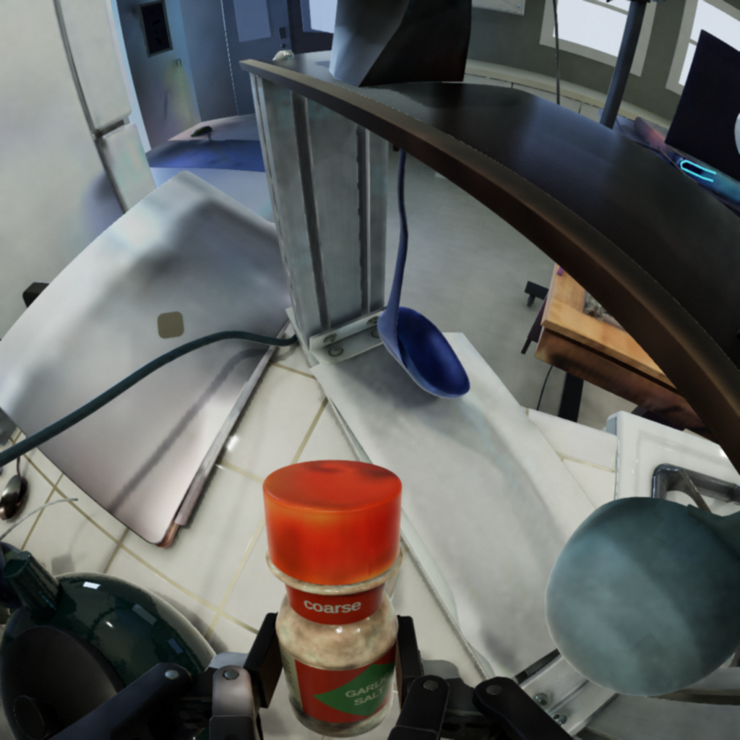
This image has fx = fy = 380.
Q1. Depth-wise, which is further back, the red capped spice bottle seen at (333, 660) or the spot at (415, 304)?
A1. the spot at (415, 304)

Q2. Depth-wise, which is further back, the spot at (399, 416) or the spot at (668, 522)?
A2. the spot at (399, 416)

Q3. Depth-wise, which is further back, the spot at (196, 545) or the spot at (97, 590)?
A3. the spot at (196, 545)

Q4. Distance of the spot at (594, 723) from the lens?
A4. 11.5 cm

Q5. Judging from the image, how far is the red capped spice bottle seen at (333, 660) from the spot at (668, 522)?
A5. 10.4 cm

Q6. What's the camera's distance to the spot at (40, 640)?
A6. 11.9 cm

